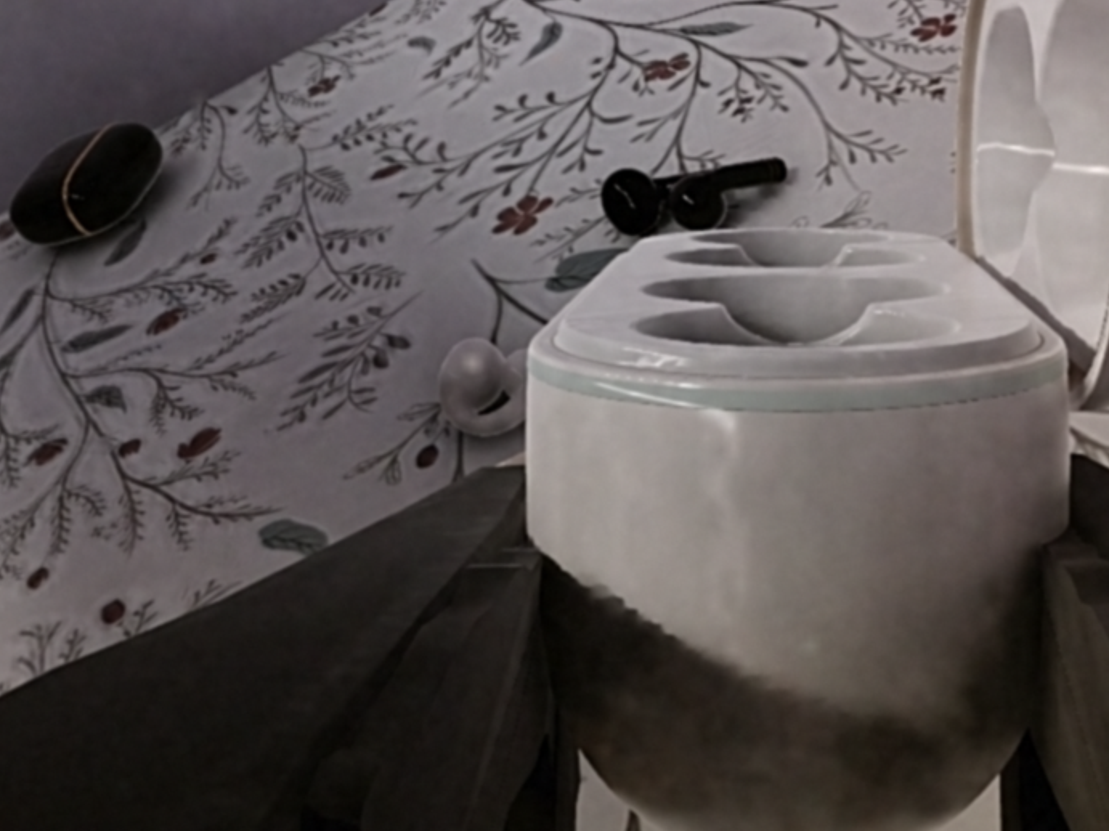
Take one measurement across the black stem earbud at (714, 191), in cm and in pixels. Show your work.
Actual size ≈ 2.8 cm
Endpoints: (674, 220), (762, 158)
Apparent size = √((762 - 674)² + (220 - 158)²) = 108 px
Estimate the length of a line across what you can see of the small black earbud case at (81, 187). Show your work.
Actual size ≈ 5.6 cm
Endpoints: (16, 231), (157, 137)
Apparent size = √((157 - 16)² + (231 - 137)²) = 169 px
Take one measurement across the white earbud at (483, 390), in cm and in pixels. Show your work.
Actual size ≈ 2.3 cm
Endpoints: (483, 338), (483, 435)
Apparent size = 435 - 338 = 97 px
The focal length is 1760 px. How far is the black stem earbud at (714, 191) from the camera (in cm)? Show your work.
Distance = focal length · actual size / apparent size = 1760 · 2.8 / 108 = 45.6 cm
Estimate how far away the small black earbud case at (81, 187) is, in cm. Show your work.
Distance = focal length · actual size / apparent size = 1760 · 5.6 / 169 = 58.3 cm
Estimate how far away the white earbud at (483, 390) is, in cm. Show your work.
Distance = focal length · actual size / apparent size = 1760 · 2.3 / 97 = 41.7 cm
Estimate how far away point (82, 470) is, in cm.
45.9
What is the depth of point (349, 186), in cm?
55.1
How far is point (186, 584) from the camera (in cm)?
39.6
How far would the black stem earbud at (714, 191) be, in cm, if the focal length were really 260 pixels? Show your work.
Distance = focal length · actual size / apparent size = 260 · 2.8 / 108 = 6.7 cm
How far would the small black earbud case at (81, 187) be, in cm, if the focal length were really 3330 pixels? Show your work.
Distance = focal length · actual size / apparent size = 3330 · 5.6 / 169 = 110.3 cm
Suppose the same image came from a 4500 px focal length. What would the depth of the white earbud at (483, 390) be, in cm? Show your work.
Distance = focal length · actual size / apparent size = 4500 · 2.3 / 97 = 106.7 cm
